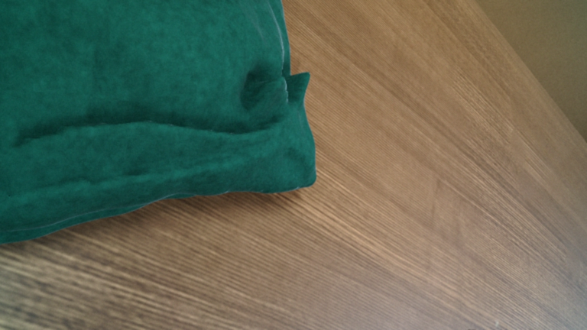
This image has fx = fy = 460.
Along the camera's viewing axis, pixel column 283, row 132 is 22 centimeters out.
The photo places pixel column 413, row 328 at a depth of 32 centimeters.
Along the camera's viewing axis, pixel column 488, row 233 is 43 centimeters out.
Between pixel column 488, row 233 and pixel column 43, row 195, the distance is 39 centimeters.
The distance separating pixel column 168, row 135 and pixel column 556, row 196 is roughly 55 centimeters.
